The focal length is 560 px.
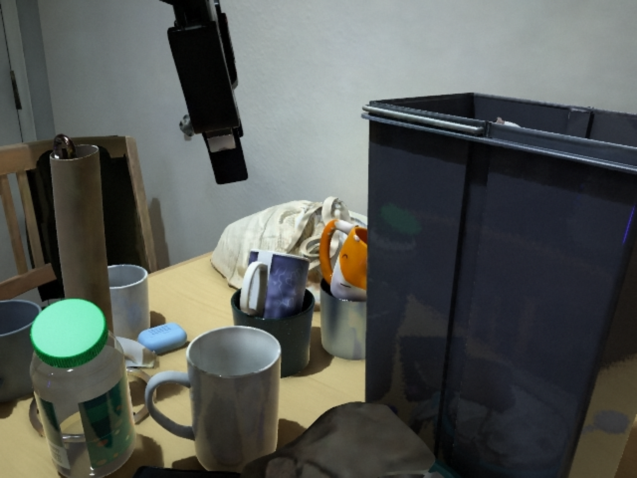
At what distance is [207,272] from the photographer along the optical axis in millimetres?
978

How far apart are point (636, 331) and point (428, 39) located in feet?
2.722

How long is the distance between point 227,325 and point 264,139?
2.372ft

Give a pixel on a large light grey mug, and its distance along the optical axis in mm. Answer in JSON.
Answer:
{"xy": [221, 369], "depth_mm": 581}

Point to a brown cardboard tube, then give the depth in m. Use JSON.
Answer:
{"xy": [89, 230], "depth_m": 0.549}

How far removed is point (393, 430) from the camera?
43.3 centimetres

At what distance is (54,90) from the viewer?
206.8 cm

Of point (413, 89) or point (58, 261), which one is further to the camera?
point (58, 261)

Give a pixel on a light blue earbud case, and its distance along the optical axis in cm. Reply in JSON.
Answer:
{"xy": [173, 335], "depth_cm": 74.3}

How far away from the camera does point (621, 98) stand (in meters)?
0.889

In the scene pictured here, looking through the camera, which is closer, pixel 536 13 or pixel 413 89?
pixel 536 13

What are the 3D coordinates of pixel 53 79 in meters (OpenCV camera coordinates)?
(-0.972, -0.585, 2.052)

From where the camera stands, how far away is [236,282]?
917 millimetres

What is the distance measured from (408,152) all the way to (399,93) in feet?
2.529

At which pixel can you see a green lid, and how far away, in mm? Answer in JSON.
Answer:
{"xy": [53, 330], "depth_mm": 471}

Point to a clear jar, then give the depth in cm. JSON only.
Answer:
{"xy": [69, 409], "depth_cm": 48.1}

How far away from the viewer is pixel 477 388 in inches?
16.49

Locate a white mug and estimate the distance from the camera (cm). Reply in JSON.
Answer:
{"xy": [267, 294], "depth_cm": 67.4}

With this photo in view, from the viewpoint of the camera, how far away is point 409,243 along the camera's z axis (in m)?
0.436

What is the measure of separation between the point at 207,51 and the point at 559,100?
2.650ft

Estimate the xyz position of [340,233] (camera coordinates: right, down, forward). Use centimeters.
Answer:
(3.7, -0.9, 91.6)

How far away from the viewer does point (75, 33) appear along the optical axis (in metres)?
1.875

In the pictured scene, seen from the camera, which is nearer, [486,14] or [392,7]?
[486,14]
